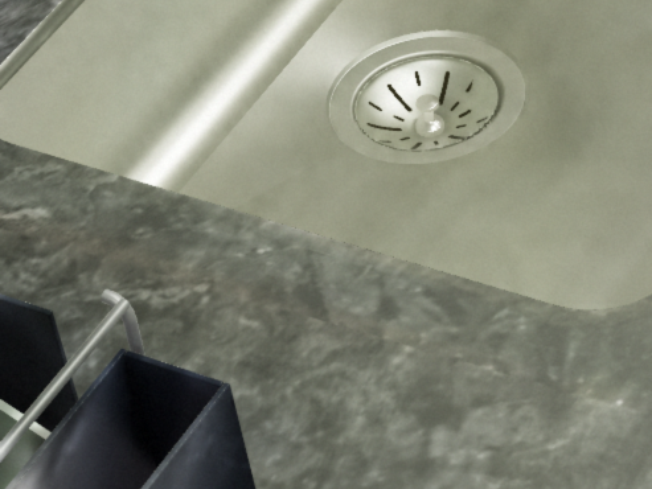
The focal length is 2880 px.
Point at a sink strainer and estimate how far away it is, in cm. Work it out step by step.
Location: (414, 94)
Endpoints: (356, 104), (498, 104)
Span in the image = 498 - 356 = 142 px
Physical span ~ 8.4 cm
Depth = focal length * physical span / span in the image = 2880 * 8.4 / 142 = 170.4 cm
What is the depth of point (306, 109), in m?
1.681
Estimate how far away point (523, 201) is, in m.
1.599
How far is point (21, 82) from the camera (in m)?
1.533
